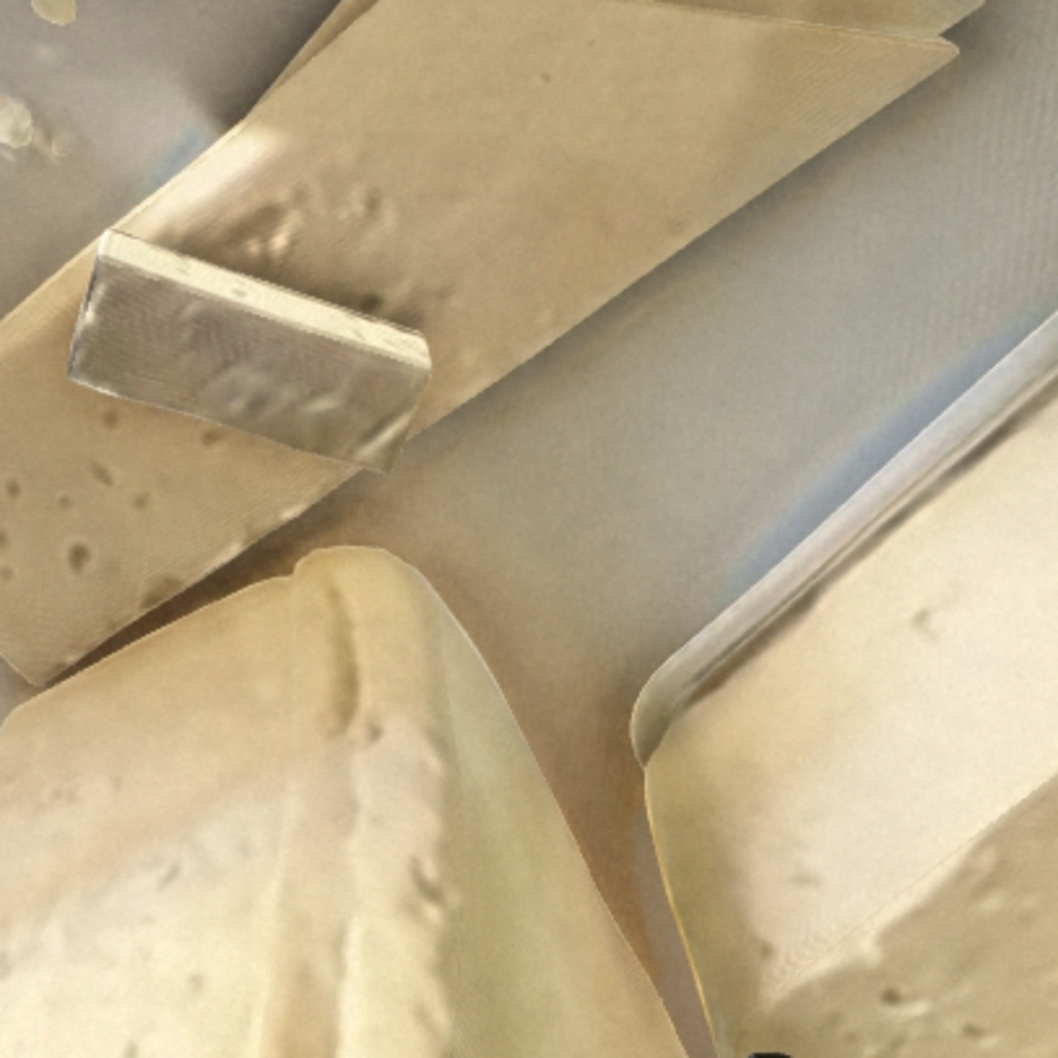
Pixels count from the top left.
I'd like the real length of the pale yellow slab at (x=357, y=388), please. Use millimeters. Somewhere around 48 mm.
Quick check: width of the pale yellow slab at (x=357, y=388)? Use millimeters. Best guess: 21 mm.
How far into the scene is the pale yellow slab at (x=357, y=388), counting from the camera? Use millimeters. 218 mm or so.
